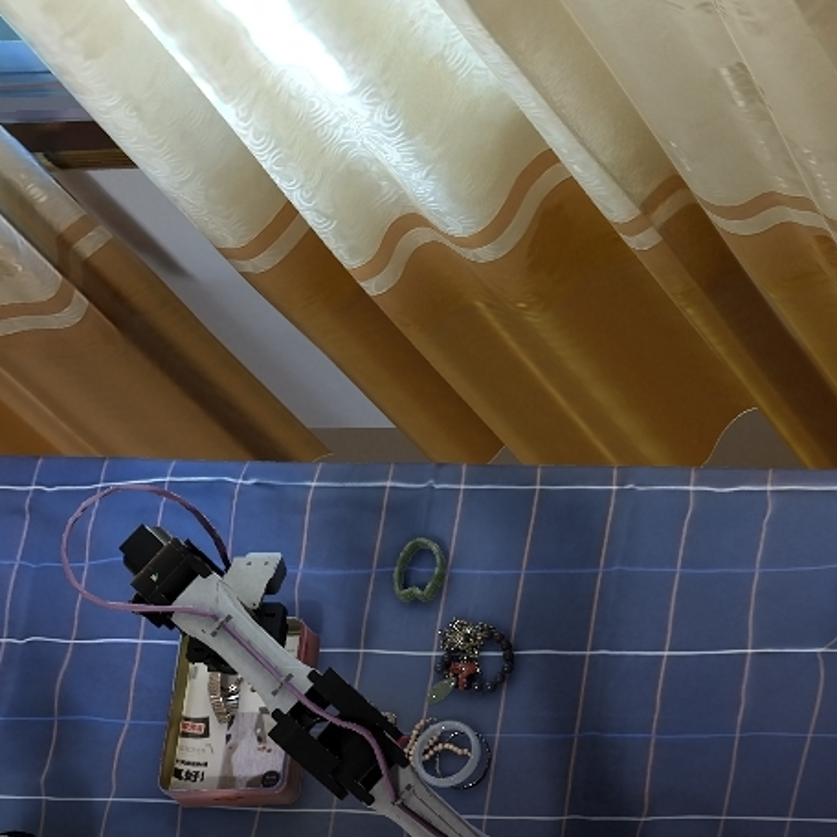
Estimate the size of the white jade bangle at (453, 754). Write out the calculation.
True size ≈ 7.6 cm
Edges: (413, 754), (480, 754)
Size in pixels = 480 - 413 = 67 px
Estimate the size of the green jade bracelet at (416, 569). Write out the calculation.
True size ≈ 6.0 cm
Edges: (395, 569), (446, 569)
Size in pixels = 446 - 395 = 51 px
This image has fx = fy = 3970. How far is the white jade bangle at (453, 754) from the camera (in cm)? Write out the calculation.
Distance = focal length × true size / size in pixels = 3970 × 7.6 / 67 = 450.3 cm
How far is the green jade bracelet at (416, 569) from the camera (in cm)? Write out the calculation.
Distance = focal length × true size / size in pixels = 3970 × 6.0 / 51 = 467.1 cm
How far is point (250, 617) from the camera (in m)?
3.95
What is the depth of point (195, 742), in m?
4.46
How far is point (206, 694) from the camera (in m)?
4.48
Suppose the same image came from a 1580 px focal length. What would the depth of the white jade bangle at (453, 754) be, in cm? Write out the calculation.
Distance = focal length × true size / size in pixels = 1580 × 7.6 / 67 = 179.2 cm
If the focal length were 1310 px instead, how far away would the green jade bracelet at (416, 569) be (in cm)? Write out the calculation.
Distance = focal length × true size / size in pixels = 1310 × 6.0 / 51 = 154.1 cm
